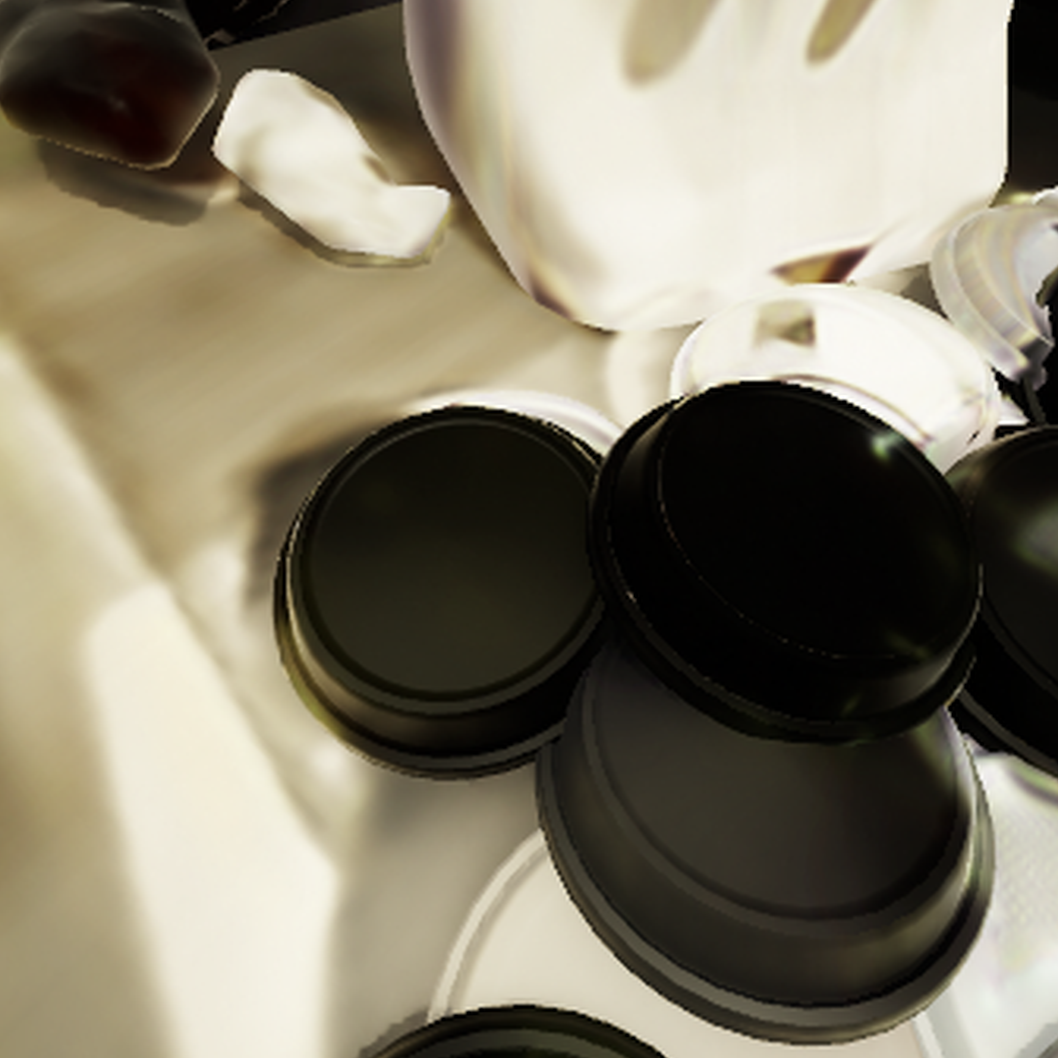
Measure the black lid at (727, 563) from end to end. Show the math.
Real size ≈ 8.0 cm
Endpoints: (589, 563), (979, 563)
Size in pixels = 979 − 589 = 390 px
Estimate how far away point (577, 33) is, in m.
0.18
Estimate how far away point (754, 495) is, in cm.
13.2
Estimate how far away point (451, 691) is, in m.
0.12
